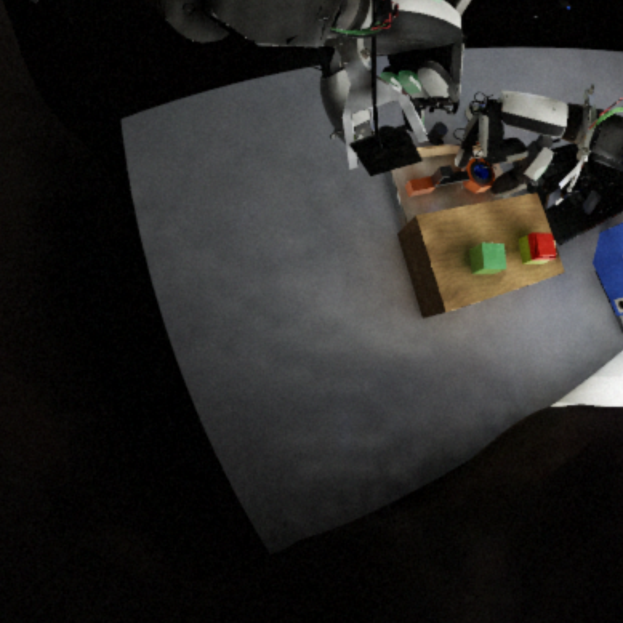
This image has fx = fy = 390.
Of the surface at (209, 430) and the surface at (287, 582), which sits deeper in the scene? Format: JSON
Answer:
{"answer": "surface at (209, 430)"}
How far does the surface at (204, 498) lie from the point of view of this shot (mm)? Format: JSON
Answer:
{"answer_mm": 622}
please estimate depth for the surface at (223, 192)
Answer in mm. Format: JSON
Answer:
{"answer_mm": 464}
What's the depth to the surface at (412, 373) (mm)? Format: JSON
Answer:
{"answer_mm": 462}
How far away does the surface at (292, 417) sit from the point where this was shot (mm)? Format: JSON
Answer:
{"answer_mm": 444}
